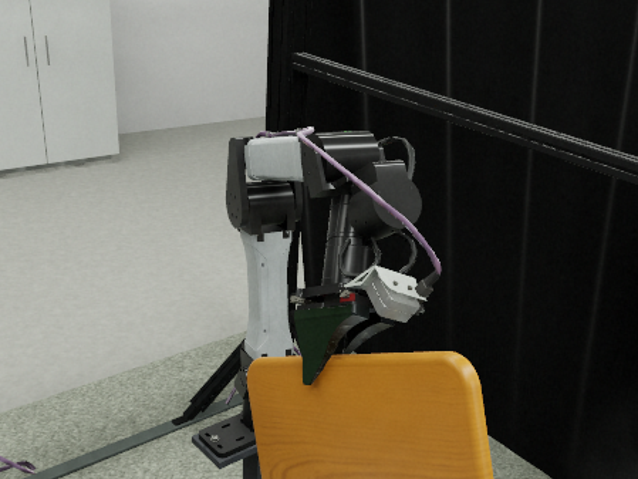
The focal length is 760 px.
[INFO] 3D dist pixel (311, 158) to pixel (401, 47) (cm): 122
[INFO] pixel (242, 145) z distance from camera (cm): 104
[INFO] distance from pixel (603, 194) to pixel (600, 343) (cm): 37
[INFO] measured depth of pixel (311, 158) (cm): 84
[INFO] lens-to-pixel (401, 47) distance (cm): 198
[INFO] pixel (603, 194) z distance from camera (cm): 167
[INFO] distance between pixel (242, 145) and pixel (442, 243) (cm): 122
